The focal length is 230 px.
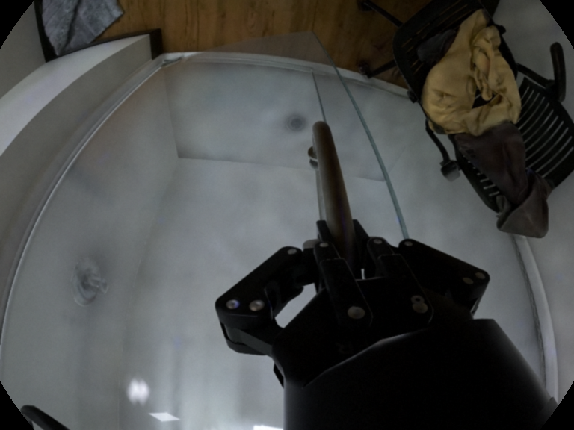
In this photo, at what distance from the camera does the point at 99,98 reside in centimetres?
52.0

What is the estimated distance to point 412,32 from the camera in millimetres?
427

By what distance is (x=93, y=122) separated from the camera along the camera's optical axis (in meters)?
0.525

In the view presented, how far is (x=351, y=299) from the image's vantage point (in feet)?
0.253

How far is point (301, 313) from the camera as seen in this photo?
83 mm

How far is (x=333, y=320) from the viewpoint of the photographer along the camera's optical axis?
0.249 ft

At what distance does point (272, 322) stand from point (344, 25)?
1.181 m

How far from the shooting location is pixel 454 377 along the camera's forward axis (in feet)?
0.083

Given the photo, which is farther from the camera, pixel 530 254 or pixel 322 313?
pixel 530 254

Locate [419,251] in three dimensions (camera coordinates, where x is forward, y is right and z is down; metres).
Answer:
(0.111, 0.074, 0.020)

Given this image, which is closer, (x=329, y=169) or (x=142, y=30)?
(x=329, y=169)

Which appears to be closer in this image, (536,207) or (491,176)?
(536,207)

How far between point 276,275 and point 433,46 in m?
0.773

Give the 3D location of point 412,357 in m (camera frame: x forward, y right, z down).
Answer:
(0.034, 0.025, 0.028)

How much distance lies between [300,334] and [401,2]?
1.274 m

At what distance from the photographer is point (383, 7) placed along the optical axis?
2.191ft

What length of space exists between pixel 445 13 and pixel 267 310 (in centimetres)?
81.3

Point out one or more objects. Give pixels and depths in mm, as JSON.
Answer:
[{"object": "black office chair", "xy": [433, 13], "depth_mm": 354}, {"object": "dark brown cloth", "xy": [503, 145], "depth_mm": 462}, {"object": "yellow cloth", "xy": [451, 82], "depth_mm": 495}]
